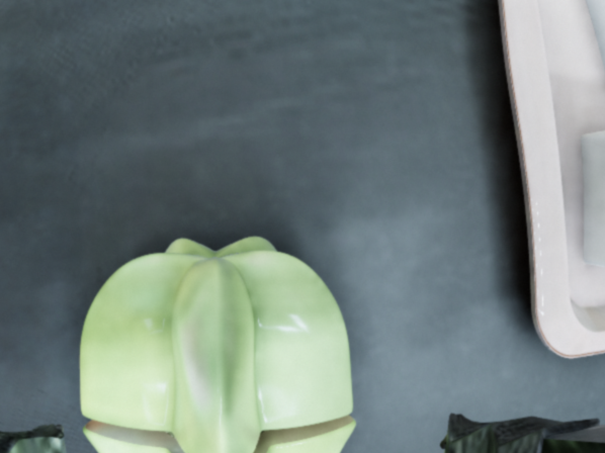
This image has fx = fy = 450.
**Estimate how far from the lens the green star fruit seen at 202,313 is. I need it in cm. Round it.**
6

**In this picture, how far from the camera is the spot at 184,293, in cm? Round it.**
6

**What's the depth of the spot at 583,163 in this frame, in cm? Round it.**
11

